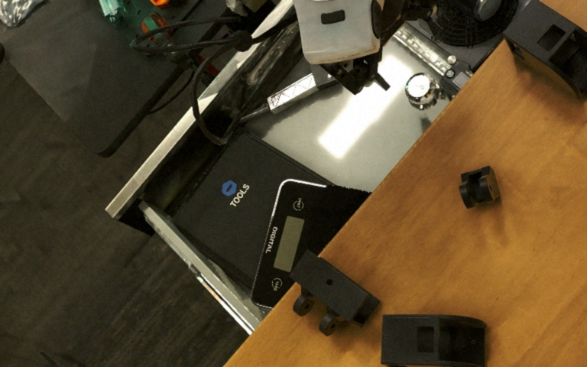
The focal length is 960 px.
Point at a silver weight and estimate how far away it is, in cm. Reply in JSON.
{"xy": [423, 96], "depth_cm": 104.4}
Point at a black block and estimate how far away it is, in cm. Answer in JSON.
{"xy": [542, 42], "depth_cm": 90.7}
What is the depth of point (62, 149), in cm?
236.4
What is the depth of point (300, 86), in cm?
117.0
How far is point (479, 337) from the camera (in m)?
0.85
